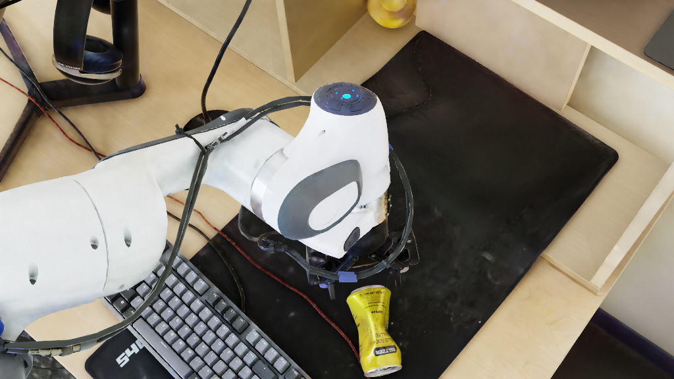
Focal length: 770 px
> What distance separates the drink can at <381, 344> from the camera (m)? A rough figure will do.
1.04 meters
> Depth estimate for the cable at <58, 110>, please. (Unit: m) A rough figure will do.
1.31 meters
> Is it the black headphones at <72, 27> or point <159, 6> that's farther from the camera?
Point <159, 6>
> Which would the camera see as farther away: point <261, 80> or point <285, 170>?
Point <261, 80>
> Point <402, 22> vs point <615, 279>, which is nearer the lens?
Point <615, 279>
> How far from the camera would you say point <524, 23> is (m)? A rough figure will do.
1.17 meters
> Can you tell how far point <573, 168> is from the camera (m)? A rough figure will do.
1.22 meters
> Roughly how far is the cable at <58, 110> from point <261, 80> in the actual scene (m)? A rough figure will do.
0.35 meters
